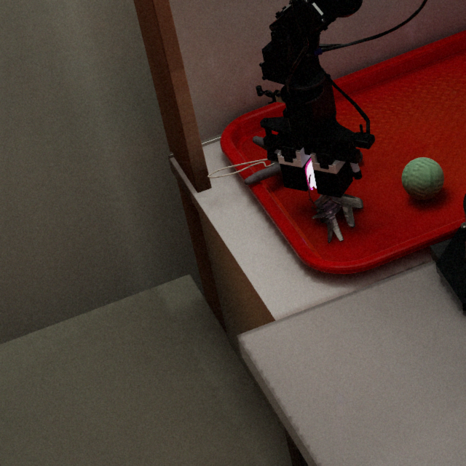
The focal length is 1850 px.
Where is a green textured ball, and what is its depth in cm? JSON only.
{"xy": [426, 179], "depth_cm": 178.7}
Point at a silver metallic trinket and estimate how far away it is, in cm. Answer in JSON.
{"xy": [330, 210], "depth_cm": 181.4}
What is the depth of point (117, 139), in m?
2.100
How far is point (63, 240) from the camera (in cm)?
214.7
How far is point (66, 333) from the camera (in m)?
2.083
